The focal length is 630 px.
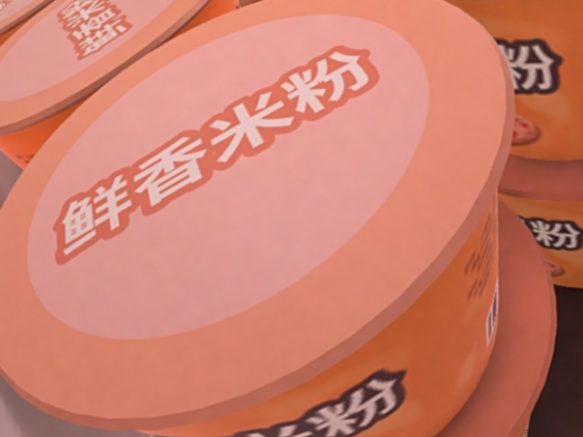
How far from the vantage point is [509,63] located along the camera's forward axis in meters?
0.178

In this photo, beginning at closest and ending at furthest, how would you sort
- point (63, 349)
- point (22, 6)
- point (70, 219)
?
1. point (63, 349)
2. point (70, 219)
3. point (22, 6)

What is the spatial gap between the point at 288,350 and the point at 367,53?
8.2 centimetres

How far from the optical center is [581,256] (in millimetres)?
237

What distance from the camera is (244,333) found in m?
0.108

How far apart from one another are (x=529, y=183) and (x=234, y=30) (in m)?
0.112

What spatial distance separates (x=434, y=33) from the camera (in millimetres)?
147

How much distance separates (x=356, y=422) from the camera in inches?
5.15

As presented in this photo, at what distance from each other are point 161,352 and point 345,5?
11.3 cm

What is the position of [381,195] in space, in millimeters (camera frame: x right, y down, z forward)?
(17, -4, 117)

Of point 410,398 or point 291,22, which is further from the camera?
point 291,22

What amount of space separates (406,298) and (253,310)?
1.07 inches

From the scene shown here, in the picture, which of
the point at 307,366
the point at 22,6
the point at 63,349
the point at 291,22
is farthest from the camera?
the point at 22,6

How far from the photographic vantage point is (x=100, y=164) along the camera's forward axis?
169mm

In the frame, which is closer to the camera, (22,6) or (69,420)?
(69,420)

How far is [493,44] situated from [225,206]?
0.229 ft

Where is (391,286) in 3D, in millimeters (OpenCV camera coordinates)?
(16, 11, 102)

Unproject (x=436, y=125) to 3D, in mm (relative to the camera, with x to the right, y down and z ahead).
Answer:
(29, -19, 124)

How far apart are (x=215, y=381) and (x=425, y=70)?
8.2 cm

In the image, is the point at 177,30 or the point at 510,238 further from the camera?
the point at 177,30

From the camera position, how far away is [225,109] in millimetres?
161

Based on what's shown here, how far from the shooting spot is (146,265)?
5.17 inches

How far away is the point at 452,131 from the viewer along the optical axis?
0.396 ft
